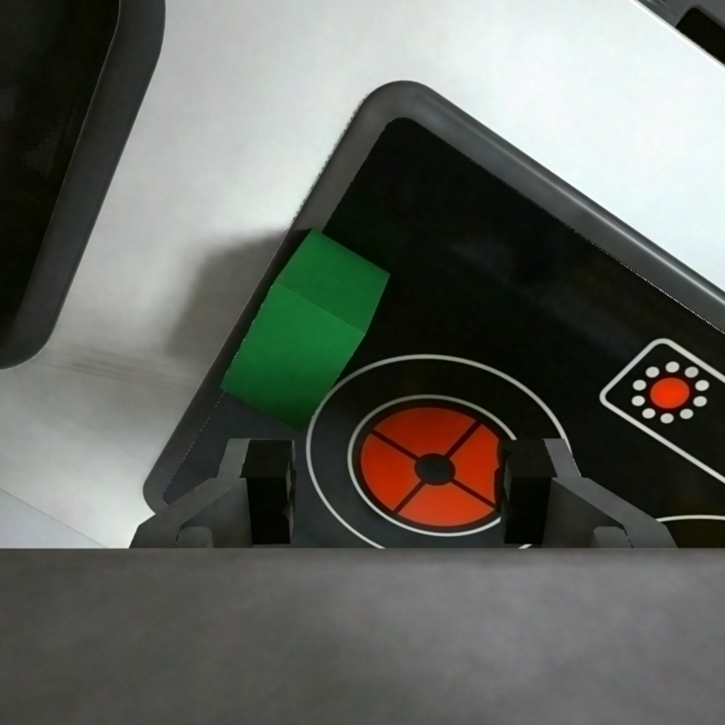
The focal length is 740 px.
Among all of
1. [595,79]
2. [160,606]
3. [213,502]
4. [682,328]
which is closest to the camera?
[160,606]

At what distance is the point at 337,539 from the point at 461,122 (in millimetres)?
159

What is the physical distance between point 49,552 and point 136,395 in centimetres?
15.0

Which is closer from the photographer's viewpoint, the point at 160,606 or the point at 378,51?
the point at 160,606

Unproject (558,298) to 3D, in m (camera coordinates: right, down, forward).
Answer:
(0.056, -0.018, 0.209)

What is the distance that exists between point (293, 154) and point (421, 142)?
3.7 cm

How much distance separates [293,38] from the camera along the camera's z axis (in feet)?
0.625

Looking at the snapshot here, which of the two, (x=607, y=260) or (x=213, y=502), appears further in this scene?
(x=607, y=260)

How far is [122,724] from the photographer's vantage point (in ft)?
0.298

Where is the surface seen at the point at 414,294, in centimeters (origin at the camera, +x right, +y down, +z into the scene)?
(1.5, -2.0, 21.8)

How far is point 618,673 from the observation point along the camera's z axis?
97 millimetres

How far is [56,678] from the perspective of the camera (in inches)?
3.81

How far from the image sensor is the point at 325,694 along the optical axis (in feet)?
0.309

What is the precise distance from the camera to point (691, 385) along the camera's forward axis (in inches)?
8.44

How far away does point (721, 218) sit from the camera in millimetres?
191

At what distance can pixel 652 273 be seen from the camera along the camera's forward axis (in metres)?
0.199

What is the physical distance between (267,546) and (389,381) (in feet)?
0.312
